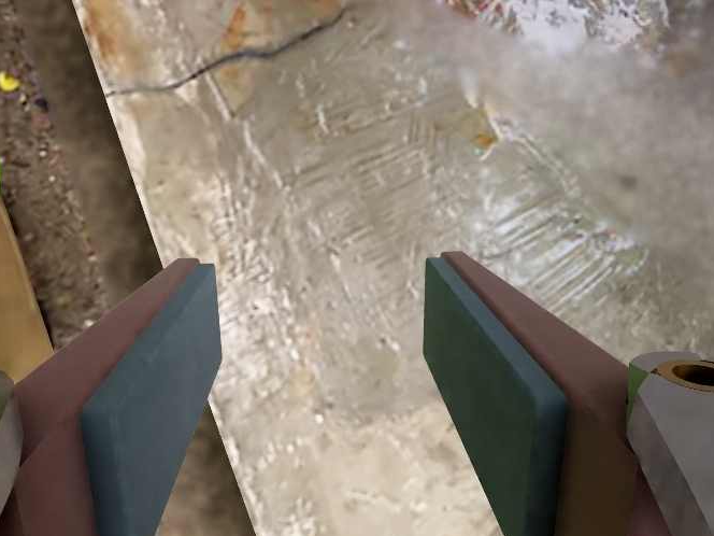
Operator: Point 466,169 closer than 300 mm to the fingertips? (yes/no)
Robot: Yes.
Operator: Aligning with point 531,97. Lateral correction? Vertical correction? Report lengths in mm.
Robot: In the wrist camera view, aligning the jaws with point 531,97 takes a move of 121 mm to the right and 45 mm up.
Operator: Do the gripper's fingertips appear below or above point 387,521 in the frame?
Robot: In the frame, the gripper's fingertips are above point 387,521.
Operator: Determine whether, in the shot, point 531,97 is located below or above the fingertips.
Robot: In the shot, point 531,97 is above the fingertips.
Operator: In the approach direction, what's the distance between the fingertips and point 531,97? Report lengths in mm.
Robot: The gripper's remaining advance to be level with point 531,97 is 253 mm.
